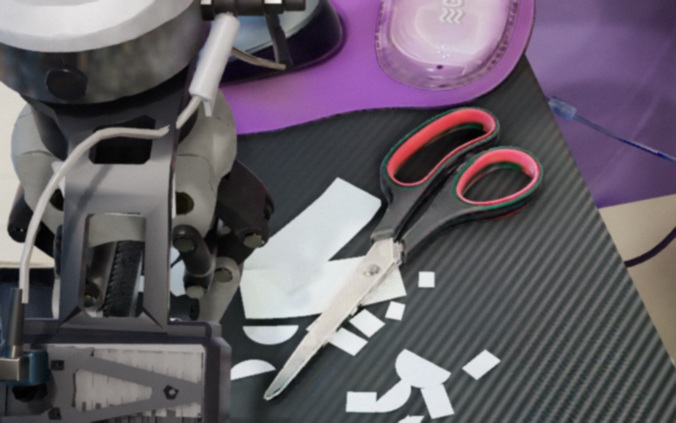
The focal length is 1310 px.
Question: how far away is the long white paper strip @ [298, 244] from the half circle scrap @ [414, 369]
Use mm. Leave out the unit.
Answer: 85

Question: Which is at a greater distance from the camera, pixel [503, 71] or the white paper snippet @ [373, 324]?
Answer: pixel [503, 71]

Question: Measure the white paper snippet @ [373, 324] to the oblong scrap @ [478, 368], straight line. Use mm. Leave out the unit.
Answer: 48

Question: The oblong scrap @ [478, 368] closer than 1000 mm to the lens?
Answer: Yes

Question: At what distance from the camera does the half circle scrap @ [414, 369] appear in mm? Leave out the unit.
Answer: 525

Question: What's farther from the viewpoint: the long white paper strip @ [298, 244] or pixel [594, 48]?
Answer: pixel [594, 48]

